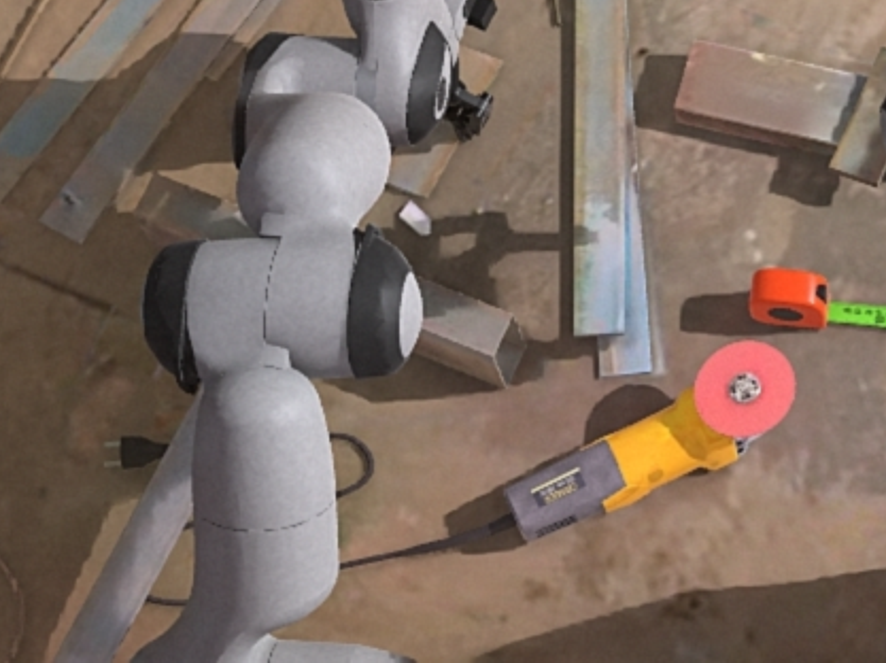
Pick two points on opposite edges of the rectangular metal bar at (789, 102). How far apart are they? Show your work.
True size: about 16.7 cm
Edge pixels: (682, 79), (849, 116)
Size in the image = sqrt((849 - 682)^2 + (116 - 79)^2) = 171 px
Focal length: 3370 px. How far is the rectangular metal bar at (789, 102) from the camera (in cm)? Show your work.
Distance from the camera = focal length * true size / size in the image = 3370 * 16.7 / 171 = 329.1 cm
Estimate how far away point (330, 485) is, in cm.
260.9
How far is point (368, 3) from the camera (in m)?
2.96
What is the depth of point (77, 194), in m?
3.27
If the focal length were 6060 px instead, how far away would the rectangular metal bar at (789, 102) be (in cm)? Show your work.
Distance from the camera = focal length * true size / size in the image = 6060 * 16.7 / 171 = 591.8 cm
